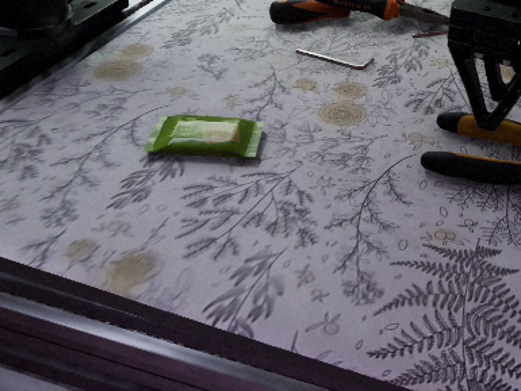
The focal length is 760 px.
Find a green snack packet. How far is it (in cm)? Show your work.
Pixel: (238, 140)
Edges: (151, 133), (259, 139)
Apparent size = √((259 - 151)² + (139 - 133)²) = 108 px
Actual size ≈ 8.0 cm
Distance from the camera = focal length · actual size / apparent size = 760 · 8.0 / 108 = 56.3 cm
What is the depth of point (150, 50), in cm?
69.3
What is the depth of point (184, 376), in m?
0.425
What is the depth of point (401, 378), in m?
0.393
